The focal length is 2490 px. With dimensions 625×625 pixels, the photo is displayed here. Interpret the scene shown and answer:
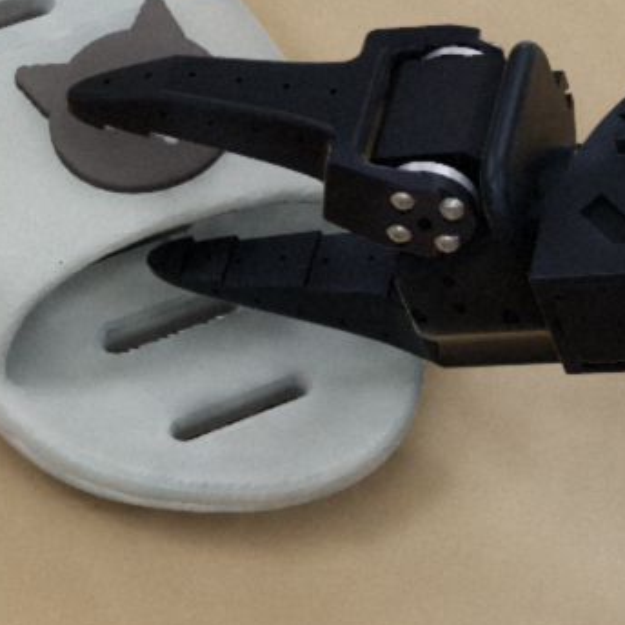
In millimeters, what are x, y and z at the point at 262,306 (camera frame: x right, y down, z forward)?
(-11, -1, 557)

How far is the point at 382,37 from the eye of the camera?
522 mm

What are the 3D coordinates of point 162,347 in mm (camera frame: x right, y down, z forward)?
(-35, 8, 575)

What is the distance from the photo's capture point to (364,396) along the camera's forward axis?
56.9 cm

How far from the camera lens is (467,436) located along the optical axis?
581mm

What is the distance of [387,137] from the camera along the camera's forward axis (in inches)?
19.92

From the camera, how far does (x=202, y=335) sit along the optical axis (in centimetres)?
57.8

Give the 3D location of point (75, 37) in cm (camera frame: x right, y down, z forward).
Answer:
(-5.4, -6.2, 56.7)

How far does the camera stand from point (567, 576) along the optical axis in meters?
0.559

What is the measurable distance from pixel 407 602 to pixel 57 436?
86 mm

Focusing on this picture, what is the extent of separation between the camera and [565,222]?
0.495 m

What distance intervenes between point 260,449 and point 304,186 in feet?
0.198

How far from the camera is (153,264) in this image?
562 mm

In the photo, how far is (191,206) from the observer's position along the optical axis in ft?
1.816

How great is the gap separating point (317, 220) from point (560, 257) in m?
0.120
